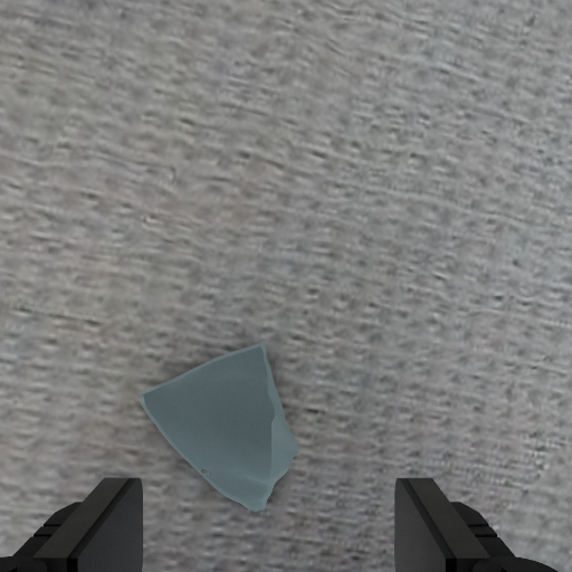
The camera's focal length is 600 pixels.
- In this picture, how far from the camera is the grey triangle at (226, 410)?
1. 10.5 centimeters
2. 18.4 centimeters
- 2. 18.4 centimeters
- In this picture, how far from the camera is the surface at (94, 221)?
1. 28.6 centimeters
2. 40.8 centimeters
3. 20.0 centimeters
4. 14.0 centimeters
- 3. 20.0 centimeters
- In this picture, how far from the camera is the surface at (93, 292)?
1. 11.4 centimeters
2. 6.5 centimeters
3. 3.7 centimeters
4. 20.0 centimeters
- 4. 20.0 centimeters
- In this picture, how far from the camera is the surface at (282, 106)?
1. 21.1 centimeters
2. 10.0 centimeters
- 1. 21.1 centimeters
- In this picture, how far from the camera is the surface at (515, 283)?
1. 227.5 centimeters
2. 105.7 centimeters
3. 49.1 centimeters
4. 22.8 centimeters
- 4. 22.8 centimeters
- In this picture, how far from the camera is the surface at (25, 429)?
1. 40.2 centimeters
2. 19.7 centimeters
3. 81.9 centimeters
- 2. 19.7 centimeters
